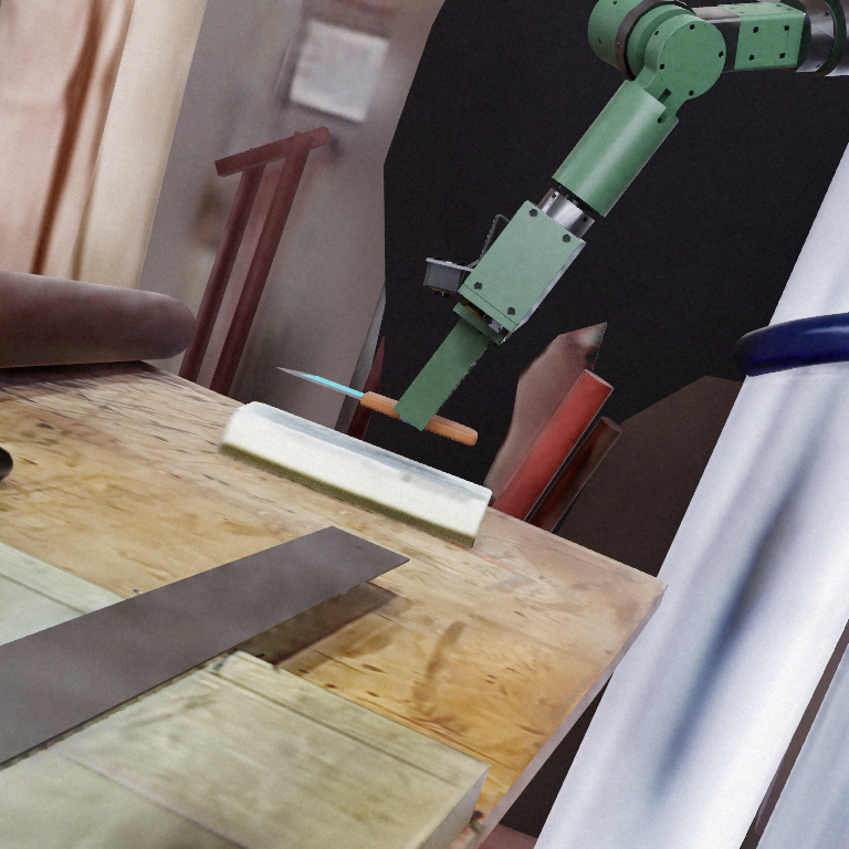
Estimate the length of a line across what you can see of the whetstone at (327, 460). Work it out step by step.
Physical size ≈ 18.0 cm
Edges: (226, 422), (481, 519)
Apparent size = √((481 − 226)² + (519 − 422)²) = 273 px
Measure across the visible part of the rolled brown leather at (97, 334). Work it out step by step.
Physical size ≈ 5.8 cm
Edges: (97, 284), (97, 362)
Apparent size = 362 − 284 = 78 px
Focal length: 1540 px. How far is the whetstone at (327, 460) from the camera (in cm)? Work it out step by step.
Depth = focal length × physical size / apparent size = 1540 × 18.0 / 273 = 101.5 cm
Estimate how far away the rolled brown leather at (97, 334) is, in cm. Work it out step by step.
Depth = focal length × physical size / apparent size = 1540 × 5.8 / 78 = 114.5 cm
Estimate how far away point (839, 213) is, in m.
1.836
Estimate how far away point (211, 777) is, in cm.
48.6
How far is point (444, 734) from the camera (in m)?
0.668
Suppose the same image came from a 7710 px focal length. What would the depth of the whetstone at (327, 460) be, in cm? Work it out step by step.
Depth = focal length × physical size / apparent size = 7710 × 18.0 / 273 = 508.4 cm
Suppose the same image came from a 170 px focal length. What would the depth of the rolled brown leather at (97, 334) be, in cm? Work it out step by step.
Depth = focal length × physical size / apparent size = 170 × 5.8 / 78 = 12.6 cm
